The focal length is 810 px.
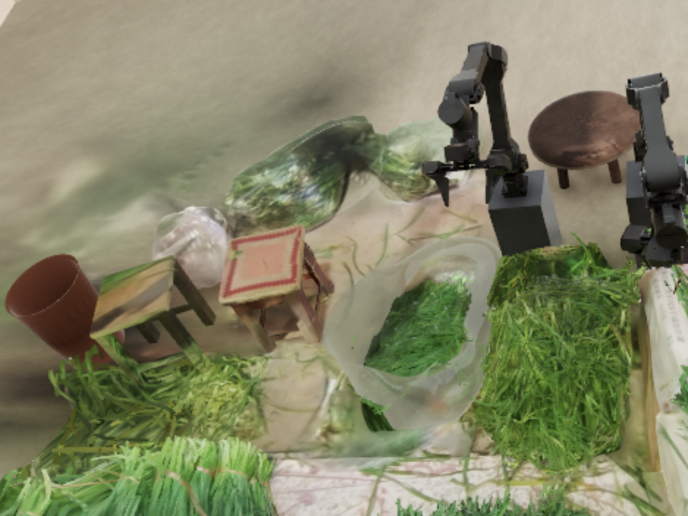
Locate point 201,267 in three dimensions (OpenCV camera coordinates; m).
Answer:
(-0.469, 0.031, 2.667)

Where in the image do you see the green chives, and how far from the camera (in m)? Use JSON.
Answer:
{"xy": [433, 373], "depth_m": 2.019}

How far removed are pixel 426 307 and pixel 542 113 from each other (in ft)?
2.39

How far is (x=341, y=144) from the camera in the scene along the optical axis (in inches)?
108.18

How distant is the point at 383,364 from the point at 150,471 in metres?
0.65

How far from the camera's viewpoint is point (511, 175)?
2096mm

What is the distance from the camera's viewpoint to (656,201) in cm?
153.8

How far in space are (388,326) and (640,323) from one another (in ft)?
2.26

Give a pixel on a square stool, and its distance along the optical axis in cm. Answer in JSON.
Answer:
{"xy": [298, 307], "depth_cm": 229.9}

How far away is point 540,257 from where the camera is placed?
2.12 metres

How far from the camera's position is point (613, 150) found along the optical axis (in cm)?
229.1

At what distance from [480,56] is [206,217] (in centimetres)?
120.3

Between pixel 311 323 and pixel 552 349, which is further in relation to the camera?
pixel 311 323

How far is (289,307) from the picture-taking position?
7.550 ft

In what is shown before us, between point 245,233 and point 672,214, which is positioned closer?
point 672,214

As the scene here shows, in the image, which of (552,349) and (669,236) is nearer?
(669,236)

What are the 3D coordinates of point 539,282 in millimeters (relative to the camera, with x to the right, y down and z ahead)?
(511, 63, 2115)

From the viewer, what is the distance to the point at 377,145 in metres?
2.77

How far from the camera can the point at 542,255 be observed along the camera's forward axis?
2119 mm
